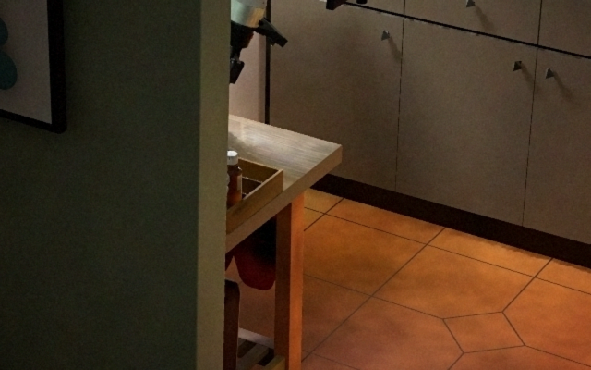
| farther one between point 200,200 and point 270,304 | point 270,304 |
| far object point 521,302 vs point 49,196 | point 521,302 |
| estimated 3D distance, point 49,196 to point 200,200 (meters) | 0.38 |
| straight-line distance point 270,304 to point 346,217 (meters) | 0.58 |
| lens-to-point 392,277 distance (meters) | 5.53 |
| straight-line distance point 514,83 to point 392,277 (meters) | 0.68 |
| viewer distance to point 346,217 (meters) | 5.84 |
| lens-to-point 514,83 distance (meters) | 5.42 |
